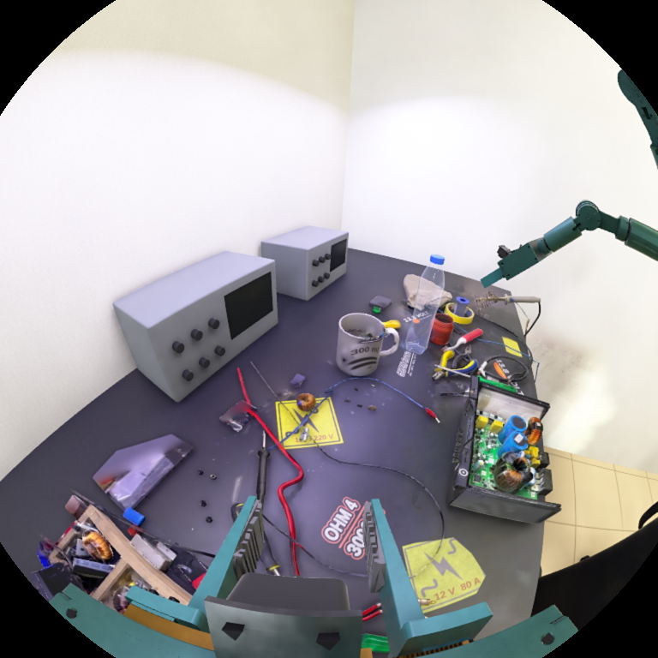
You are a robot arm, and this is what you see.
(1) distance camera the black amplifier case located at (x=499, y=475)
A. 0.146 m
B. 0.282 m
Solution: B
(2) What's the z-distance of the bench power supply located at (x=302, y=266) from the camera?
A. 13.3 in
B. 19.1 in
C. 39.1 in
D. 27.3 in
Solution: D
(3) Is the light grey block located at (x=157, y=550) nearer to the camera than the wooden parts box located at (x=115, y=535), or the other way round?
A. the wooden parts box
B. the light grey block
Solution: A
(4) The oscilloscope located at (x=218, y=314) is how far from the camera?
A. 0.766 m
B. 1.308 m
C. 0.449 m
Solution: C
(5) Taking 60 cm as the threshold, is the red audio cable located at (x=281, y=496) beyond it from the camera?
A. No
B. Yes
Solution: A
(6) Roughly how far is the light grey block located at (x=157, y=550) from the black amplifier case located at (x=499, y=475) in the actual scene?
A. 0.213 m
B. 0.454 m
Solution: B
